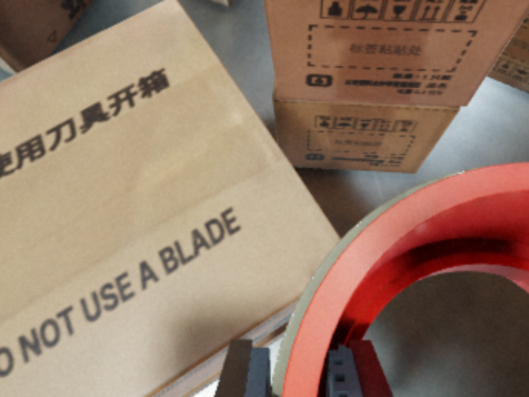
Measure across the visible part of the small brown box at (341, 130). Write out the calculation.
Actual size ≈ 12.9 cm
Edge pixels: (275, 120), (434, 145)
Size in the image = √((434 - 275)² + (145 - 120)²) = 161 px
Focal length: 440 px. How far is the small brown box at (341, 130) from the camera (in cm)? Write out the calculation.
Depth = focal length × actual size / size in the image = 440 × 12.9 / 161 = 35.3 cm
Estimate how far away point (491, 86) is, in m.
0.443
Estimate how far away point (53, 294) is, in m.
0.147
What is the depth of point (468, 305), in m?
0.382
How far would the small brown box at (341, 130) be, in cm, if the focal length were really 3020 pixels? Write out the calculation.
Depth = focal length × actual size / size in the image = 3020 × 12.9 / 161 = 242.0 cm
